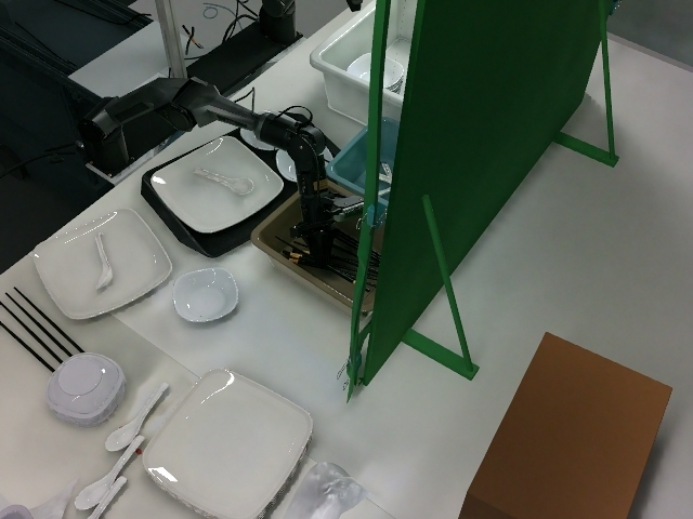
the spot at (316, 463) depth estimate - 4.5 ft
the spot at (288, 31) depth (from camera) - 6.8 ft
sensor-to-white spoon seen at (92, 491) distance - 4.4 ft
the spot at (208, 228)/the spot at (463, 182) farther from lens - the spot at (208, 228)
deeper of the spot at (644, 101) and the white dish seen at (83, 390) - the spot at (644, 101)
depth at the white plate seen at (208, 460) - 4.4 ft
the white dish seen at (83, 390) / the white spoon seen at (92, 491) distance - 0.6 ft
